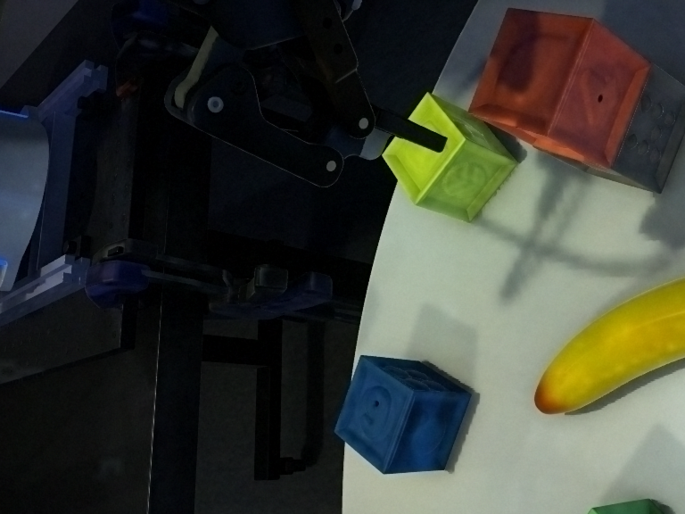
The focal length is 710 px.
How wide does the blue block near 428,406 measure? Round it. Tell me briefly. Close to 0.07 m.
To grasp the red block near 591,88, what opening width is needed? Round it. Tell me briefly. Close to 0.07 m.
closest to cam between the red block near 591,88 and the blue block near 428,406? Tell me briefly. It's the red block.
